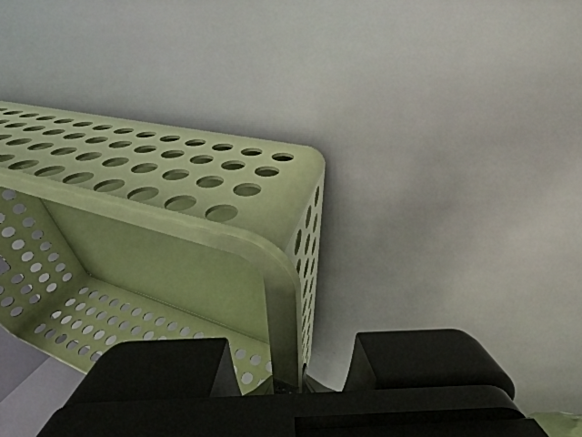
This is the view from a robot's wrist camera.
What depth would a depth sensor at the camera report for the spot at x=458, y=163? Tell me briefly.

Looks like 11.8 centimeters.

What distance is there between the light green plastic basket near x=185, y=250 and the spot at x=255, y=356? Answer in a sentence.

They're about 14.7 centimeters apart.

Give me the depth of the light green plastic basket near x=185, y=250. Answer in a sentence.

I'd say 22.1 centimeters.

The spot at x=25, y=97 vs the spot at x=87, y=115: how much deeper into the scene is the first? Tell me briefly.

About 2.7 centimeters further away.

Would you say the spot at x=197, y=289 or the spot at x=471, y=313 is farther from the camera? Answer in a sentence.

My answer is the spot at x=197, y=289.

